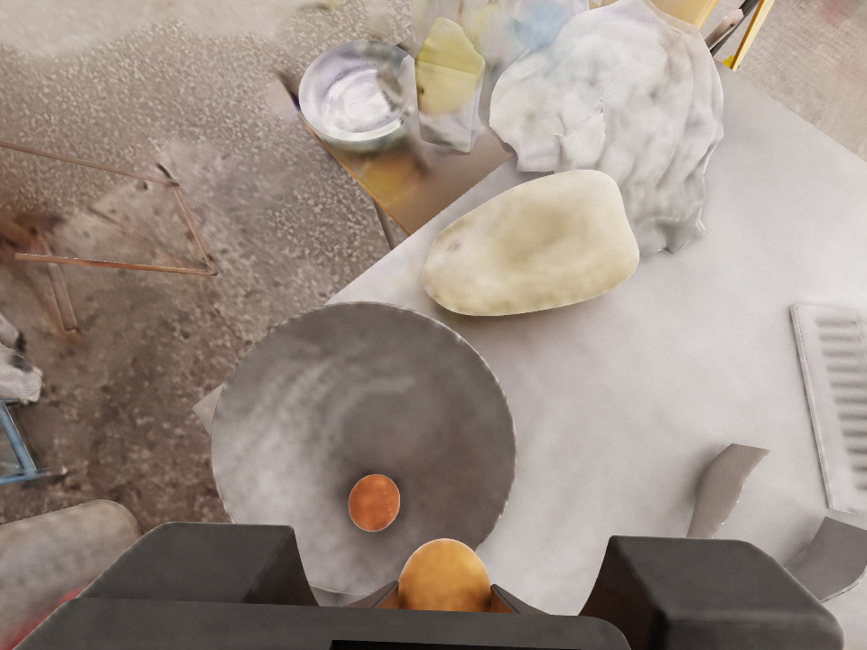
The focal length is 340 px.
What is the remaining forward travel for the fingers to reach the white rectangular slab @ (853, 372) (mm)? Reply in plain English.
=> Along the tool axis, the white rectangular slab sits beyond the tool tip by 153 mm.
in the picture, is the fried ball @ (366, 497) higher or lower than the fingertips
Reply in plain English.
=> In the picture, the fried ball @ (366, 497) appears higher than the fingertips.
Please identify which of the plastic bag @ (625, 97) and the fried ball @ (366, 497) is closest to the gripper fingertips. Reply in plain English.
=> Of the plastic bag @ (625, 97) and the fried ball @ (366, 497), the one with less distance to the fingertips is the fried ball.
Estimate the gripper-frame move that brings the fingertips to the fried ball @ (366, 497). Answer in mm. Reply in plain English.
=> In the gripper's own frame, the offset from the fingertips to the fried ball @ (366, 497) is 53 mm left, 31 mm down and 89 mm forward.
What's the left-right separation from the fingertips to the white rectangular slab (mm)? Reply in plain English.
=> For the fingers to line up with the white rectangular slab, the hand should shift 316 mm right.
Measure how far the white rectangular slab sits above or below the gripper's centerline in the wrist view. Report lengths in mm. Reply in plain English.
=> The up/down move of the end effector in its own frame that lines it up with the white rectangular slab is 37 mm up.
